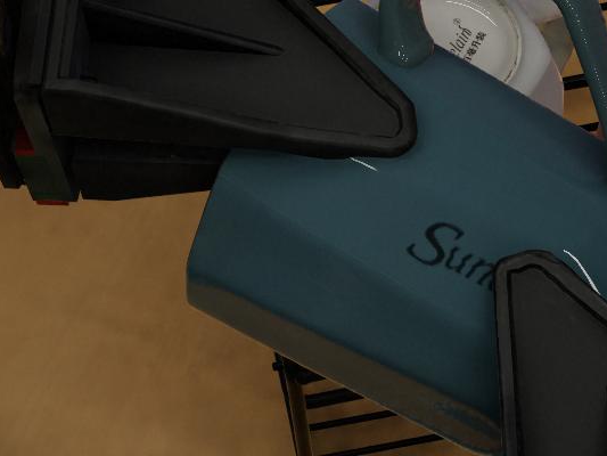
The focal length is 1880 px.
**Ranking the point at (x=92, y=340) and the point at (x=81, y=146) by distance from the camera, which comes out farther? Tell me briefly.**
The point at (x=92, y=340), it's more distant.

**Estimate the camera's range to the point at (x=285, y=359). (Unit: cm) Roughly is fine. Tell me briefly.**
The depth is 60 cm.

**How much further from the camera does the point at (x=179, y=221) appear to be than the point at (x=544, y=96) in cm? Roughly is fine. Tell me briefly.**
The gap is 27 cm.

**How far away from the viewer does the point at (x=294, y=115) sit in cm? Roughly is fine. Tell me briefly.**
Its depth is about 41 cm.

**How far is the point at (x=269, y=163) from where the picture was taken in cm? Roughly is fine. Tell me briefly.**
The depth is 42 cm.

